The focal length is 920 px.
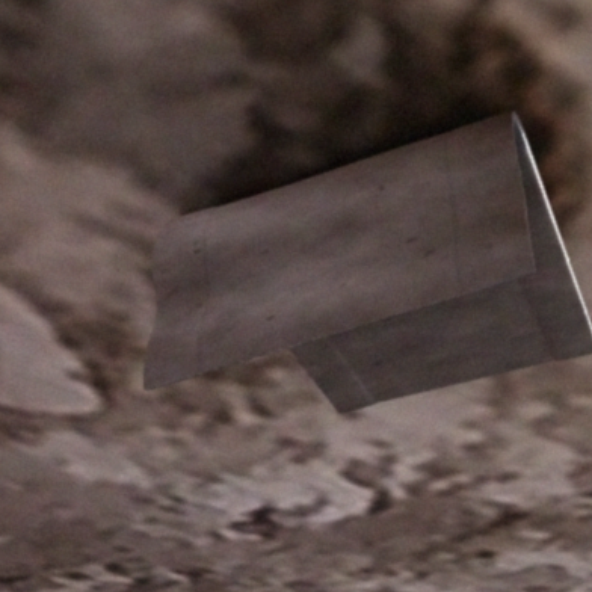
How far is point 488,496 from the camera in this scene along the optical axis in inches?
8.91

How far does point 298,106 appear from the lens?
0.131 m

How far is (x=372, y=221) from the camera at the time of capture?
0.395ft

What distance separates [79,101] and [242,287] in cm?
3.6

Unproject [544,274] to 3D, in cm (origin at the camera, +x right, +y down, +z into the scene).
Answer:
(4.2, -0.4, 15.4)

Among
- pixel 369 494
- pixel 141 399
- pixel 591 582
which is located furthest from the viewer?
pixel 591 582

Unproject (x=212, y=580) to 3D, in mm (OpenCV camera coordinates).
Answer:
(-25, 86, 277)

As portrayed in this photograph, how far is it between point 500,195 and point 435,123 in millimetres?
24

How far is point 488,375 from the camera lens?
0.180 meters

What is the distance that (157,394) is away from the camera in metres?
0.194

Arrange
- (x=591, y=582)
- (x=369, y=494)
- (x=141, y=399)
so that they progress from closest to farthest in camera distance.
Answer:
1. (x=141, y=399)
2. (x=369, y=494)
3. (x=591, y=582)

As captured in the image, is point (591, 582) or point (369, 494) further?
point (591, 582)

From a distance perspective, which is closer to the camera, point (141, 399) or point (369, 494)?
point (141, 399)

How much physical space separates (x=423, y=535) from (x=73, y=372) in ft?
0.361

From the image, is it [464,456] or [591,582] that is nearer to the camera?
[464,456]

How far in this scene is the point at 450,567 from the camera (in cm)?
26.3

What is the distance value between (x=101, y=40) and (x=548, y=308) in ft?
0.288

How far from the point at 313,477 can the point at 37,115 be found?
0.119 m

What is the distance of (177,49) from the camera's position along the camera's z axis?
0.125 m

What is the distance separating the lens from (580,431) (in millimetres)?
200

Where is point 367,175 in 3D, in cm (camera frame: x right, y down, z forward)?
(1.0, -1.6, 12.4)

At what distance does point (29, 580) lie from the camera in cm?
28.1

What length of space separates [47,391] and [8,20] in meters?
0.092
